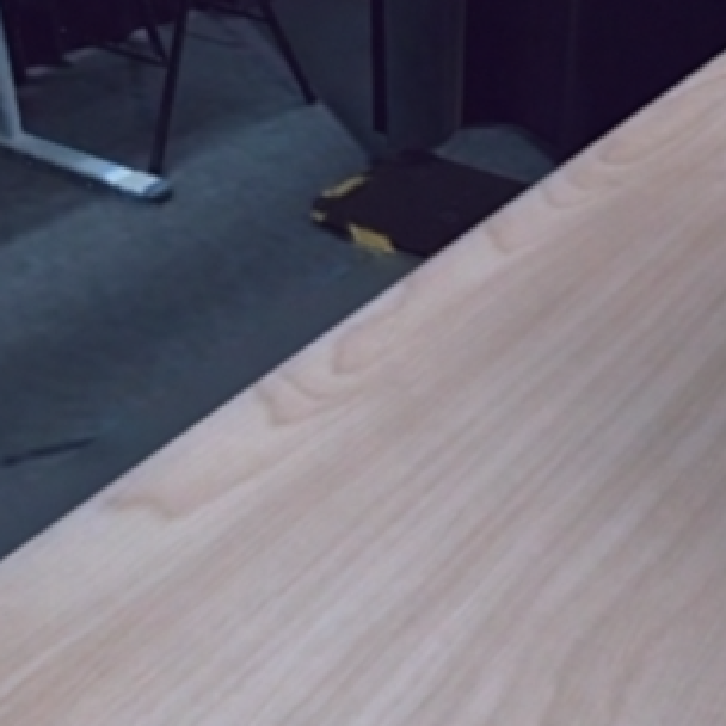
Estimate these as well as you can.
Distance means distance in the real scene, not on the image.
Pixel (201, 161) and pixel (37, 626) are 1.79 metres apart.
Between pixel (201, 161) and pixel (37, 626), the greater distance from the camera belongs to pixel (201, 161).
Pixel (321, 318) has a depth from the camera of 1.52 metres.
